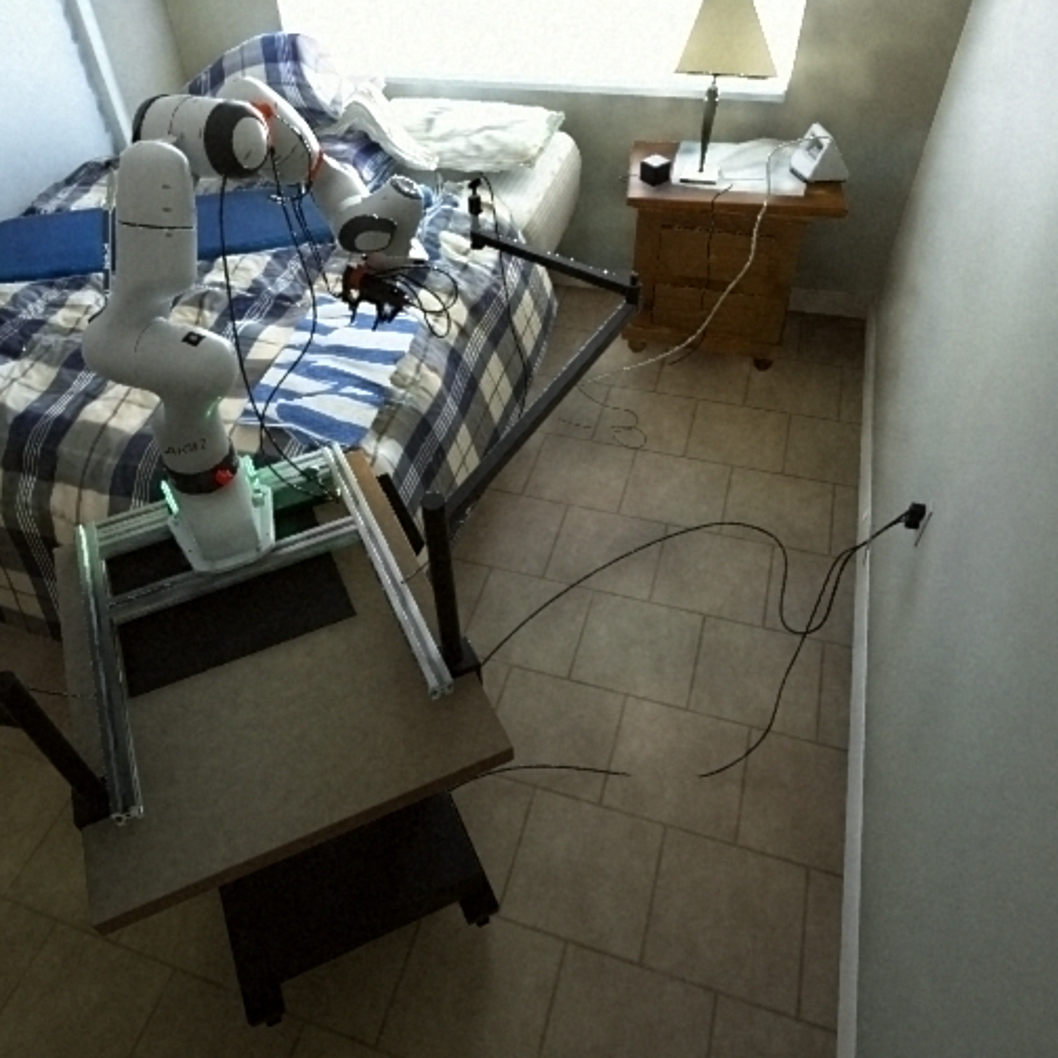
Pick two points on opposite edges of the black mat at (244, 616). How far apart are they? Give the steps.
Physical size ~ 36.7 cm
Endpoints: (123, 662), (341, 581)
Size in pixels = sqrt((341 - 123)**2 + (662 - 581)**2) = 233 px
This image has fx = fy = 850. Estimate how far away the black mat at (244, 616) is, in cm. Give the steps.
Distance from the camera = focal length * physical size / size in pixels = 850 * 36.7 / 233 = 133.9 cm
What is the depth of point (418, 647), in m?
1.30
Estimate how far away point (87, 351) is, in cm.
128.3
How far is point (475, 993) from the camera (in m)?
1.67
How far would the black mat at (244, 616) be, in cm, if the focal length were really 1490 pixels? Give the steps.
Distance from the camera = focal length * physical size / size in pixels = 1490 * 36.7 / 233 = 234.7 cm
